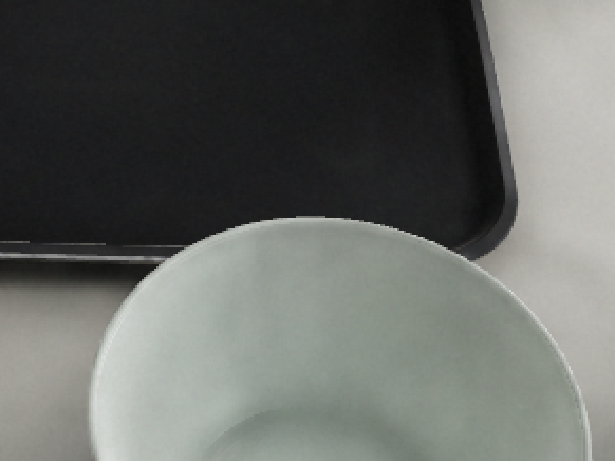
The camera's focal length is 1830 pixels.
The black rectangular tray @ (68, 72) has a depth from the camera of 555 mm.
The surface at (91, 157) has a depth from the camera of 535 mm.
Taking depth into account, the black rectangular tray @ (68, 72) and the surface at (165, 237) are 69 mm apart.
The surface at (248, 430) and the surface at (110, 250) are 65 mm apart.
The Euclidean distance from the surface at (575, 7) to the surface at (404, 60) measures 67 mm.
